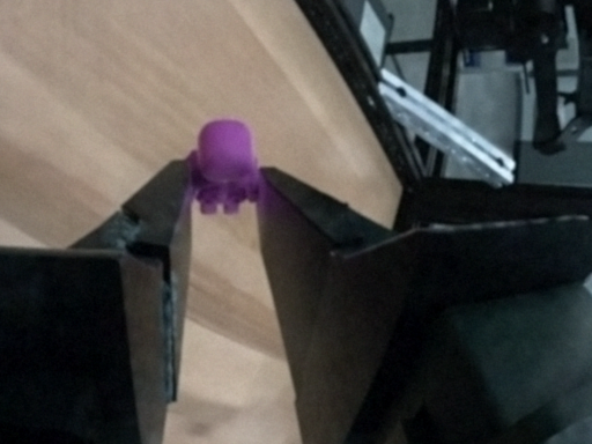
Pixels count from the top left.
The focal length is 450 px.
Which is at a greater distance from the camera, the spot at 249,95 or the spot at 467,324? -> The spot at 249,95
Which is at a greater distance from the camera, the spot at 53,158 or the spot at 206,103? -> The spot at 206,103
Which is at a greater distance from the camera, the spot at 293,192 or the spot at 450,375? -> The spot at 293,192
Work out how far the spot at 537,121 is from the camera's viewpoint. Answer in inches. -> 24.0 inches
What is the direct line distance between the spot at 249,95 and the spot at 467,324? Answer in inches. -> 7.6 inches
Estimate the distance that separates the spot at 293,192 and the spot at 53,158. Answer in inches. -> 3.7 inches
